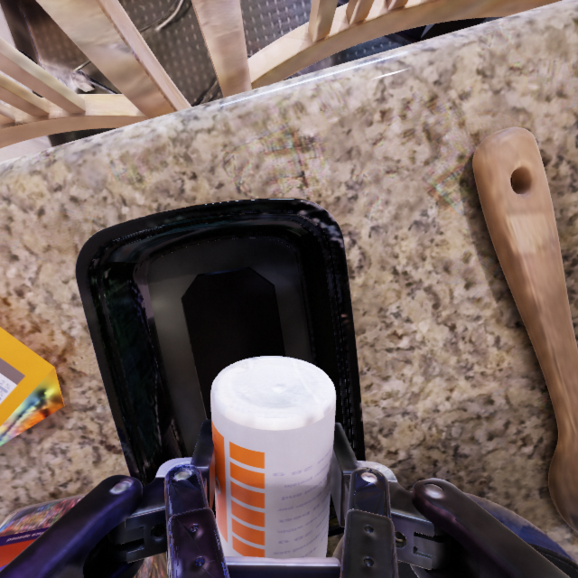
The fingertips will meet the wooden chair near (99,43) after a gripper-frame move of 123mm to the left, 239mm up and 123mm forward.
